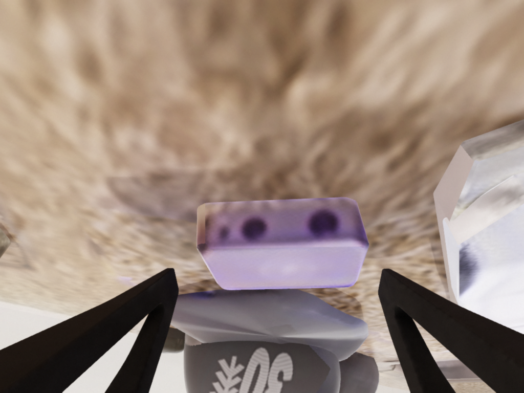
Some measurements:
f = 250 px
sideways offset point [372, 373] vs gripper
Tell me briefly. To be in line with point [372, 373], the fingertips should slide 0.170 metres to the right.
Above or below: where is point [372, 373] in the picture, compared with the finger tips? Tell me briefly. Point [372, 373] appears below the finger tips in the picture.
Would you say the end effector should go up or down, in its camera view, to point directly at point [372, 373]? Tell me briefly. In the camera picture, the jaws need to travel toward point [372, 373] by going down.
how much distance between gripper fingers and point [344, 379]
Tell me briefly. The separation between the fingertips and point [344, 379] measures 0.353 metres.
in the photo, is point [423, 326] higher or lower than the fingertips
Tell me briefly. Point [423, 326] is lower in the photo.
